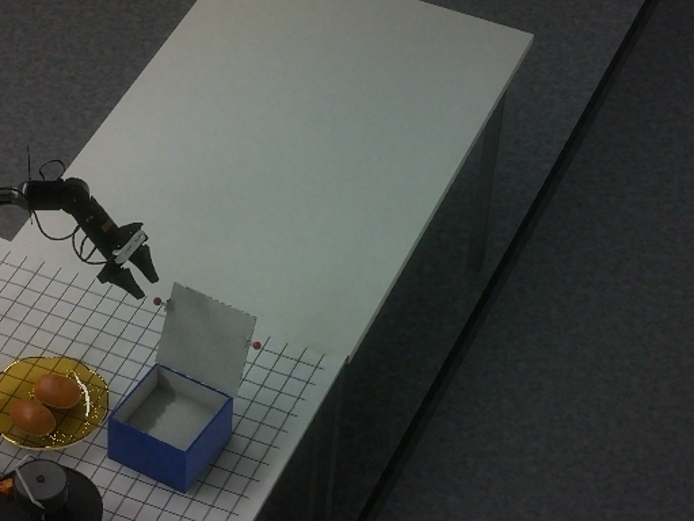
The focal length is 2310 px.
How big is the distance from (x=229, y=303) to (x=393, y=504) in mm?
861

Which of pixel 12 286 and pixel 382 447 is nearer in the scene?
pixel 12 286

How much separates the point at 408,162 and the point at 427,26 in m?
0.507

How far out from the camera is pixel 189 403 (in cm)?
454.7

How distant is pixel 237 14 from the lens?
556.4cm

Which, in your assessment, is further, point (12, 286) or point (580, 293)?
point (580, 293)

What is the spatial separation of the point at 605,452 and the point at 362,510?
67.0cm

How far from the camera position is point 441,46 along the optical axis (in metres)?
5.526

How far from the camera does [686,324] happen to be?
5.969 m

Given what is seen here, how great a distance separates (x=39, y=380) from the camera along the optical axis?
4.569 m

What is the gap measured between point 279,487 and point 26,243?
3.104 feet

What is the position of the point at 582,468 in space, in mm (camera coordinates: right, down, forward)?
(567, 502, 5582)

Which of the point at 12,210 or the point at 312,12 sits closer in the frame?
the point at 312,12

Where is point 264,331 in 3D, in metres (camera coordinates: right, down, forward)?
(-0.170, 0.147, 4.788)

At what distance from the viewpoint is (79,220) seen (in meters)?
4.406

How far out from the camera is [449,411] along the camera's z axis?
5689 millimetres

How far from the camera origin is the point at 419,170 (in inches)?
204.46

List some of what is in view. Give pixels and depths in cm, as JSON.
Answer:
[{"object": "cool box", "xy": [193, 418], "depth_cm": 451.9}]
